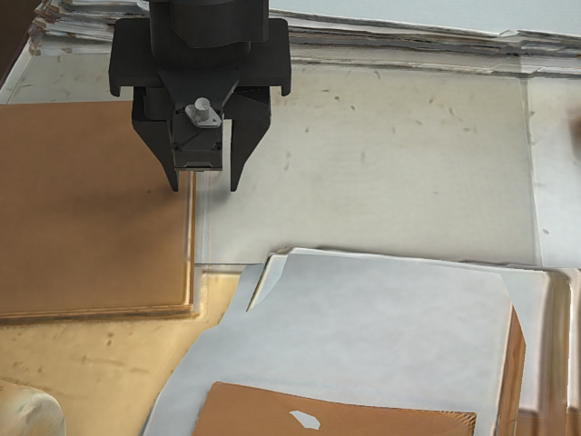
Between the spot at pixel 14,171 and the white flat sheet at 475,349, the one that comes first in depth is the white flat sheet at 475,349.
The spot at pixel 9,407 sits five hundred forty-three millimetres from the camera.
Between the spot at pixel 14,171 and the white flat sheet at 475,349, the distance is three hundred twenty-six millimetres.
The distance from the camera to the spot at pixel 532,430 is five hundred eighty-eight millimetres.
In the real scene, the spot at pixel 323,263 and the spot at pixel 217,117 are separated by one hundred twenty-seven millimetres, point to point.
Relative to the camera, the spot at pixel 217,117 sits at a depth of six hundred ten millimetres.
